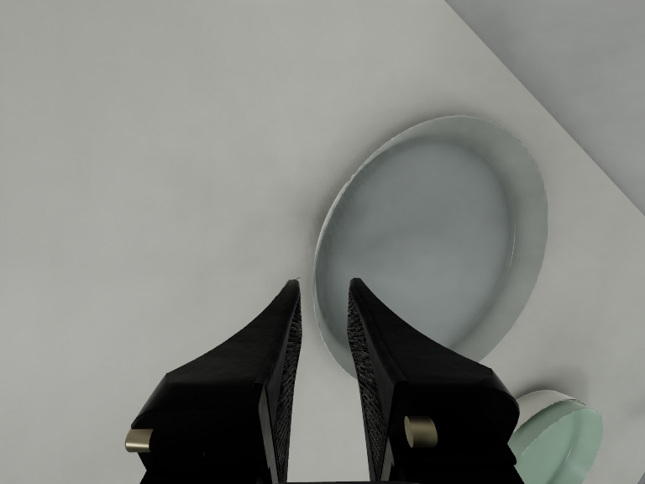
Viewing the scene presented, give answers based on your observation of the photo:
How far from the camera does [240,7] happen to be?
0.109 meters

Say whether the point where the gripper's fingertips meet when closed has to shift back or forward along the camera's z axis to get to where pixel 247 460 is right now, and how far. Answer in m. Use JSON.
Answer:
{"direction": "back", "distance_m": 0.068}

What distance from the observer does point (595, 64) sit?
0.139 meters

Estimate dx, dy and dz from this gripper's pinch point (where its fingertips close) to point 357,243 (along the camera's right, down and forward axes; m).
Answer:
(0.021, -0.027, 0.037)

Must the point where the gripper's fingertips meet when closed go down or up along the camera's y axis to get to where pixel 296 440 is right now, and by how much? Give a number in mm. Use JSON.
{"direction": "down", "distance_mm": 119}

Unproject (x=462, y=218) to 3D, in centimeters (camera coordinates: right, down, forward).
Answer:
(10.2, -1.7, 17.5)

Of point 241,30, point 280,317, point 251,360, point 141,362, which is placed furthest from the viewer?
point 141,362

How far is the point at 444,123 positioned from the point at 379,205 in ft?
0.188

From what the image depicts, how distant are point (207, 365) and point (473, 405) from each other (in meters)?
0.054

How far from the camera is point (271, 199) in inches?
5.21

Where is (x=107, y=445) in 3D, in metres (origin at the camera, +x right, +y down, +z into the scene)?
(-0.121, 0.115, 0.135)

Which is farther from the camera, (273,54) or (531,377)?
(531,377)

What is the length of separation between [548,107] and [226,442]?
0.886ft

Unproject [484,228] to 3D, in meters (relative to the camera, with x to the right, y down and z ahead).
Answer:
(0.124, -0.010, 0.184)

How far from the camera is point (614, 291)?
0.274 m

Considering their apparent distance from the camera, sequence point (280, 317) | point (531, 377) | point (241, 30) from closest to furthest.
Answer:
point (280, 317)
point (241, 30)
point (531, 377)

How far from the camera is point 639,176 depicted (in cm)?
20.9

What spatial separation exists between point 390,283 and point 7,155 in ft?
0.652

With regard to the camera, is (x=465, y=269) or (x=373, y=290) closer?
(x=373, y=290)

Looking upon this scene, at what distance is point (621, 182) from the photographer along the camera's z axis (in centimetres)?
22.7

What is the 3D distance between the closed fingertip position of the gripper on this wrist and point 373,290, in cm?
6.0

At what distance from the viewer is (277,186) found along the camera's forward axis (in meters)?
0.132

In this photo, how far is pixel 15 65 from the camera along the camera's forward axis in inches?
3.60

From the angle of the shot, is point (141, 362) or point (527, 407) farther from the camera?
point (527, 407)

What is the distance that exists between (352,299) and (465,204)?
0.427 ft

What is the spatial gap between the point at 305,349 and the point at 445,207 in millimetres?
137

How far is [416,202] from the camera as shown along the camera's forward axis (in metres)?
0.159
